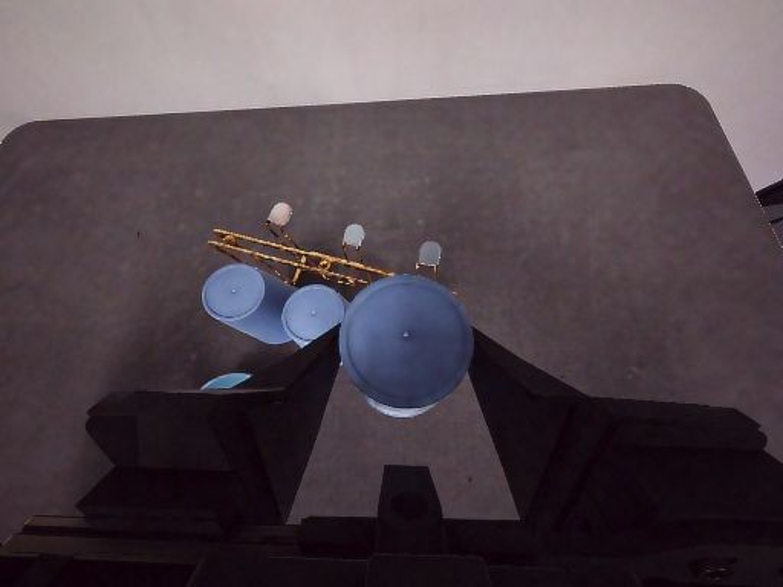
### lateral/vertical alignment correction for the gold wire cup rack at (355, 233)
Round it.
Left 5 cm / up 3 cm.

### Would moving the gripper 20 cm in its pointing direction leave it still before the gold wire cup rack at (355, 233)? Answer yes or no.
No.

